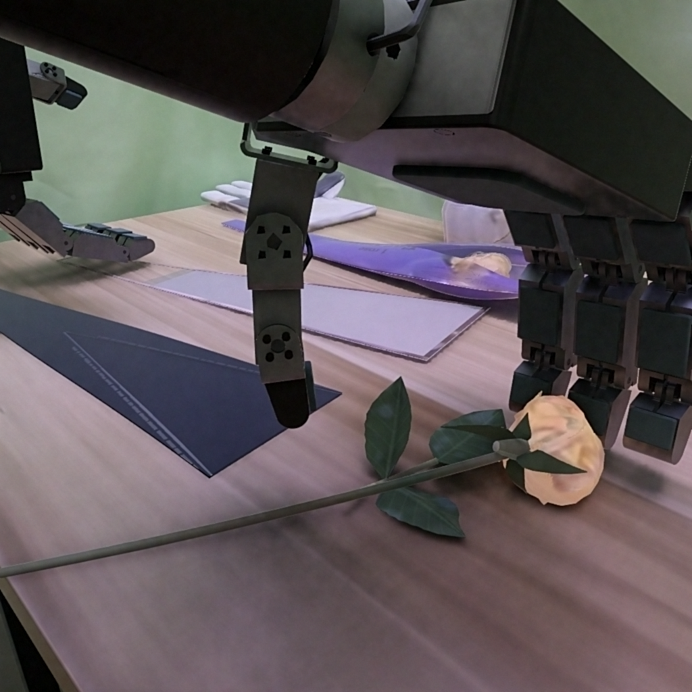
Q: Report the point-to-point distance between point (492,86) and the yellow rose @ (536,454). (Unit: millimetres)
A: 205
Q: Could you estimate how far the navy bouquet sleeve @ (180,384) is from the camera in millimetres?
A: 421
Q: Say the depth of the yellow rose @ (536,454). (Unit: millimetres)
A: 312
